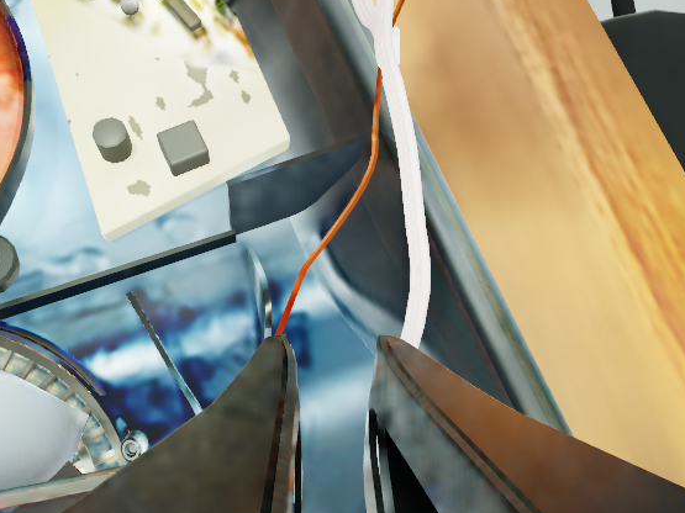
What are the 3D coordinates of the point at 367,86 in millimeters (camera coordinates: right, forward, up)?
(6, 171, 44)

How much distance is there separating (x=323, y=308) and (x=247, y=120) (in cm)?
6.4

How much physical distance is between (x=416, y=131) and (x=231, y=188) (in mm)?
49

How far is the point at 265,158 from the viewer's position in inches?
7.73

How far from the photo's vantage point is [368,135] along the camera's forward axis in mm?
175

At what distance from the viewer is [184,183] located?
7.27 inches

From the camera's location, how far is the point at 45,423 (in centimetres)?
13.9

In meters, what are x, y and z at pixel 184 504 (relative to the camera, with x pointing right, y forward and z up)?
(-0.011, 0.042, -0.018)

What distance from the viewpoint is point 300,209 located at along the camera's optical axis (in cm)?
19.2

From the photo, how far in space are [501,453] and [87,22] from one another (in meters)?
0.197

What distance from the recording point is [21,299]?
0.542 ft

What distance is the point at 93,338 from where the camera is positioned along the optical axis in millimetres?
170

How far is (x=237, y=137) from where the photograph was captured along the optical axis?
0.630 feet
